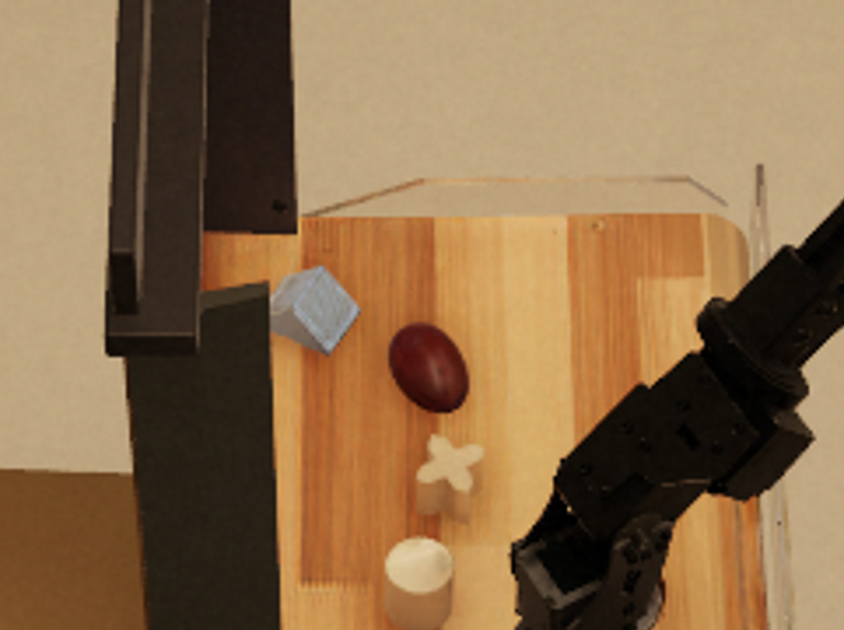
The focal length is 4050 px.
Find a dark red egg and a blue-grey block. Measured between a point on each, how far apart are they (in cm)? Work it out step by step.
Dark red egg: pixel (422, 376), depth ~ 176.6 cm
Blue-grey block: pixel (327, 323), depth ~ 178.7 cm
Offset in the image plane ~ 4.8 cm
Depth offset = 178.7 - 176.6 = 2.1 cm
Total distance = sqrt(offset in the image plane**2 + depth offset**2) = sqrt(4.8**2 + 2.1**2) = 5.2 cm
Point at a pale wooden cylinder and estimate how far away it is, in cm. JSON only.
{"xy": [407, 582], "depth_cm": 168.3}
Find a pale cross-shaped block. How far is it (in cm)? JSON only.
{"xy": [453, 474], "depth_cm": 172.2}
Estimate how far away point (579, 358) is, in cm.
178.8
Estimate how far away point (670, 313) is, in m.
1.803
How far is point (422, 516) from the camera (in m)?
1.739
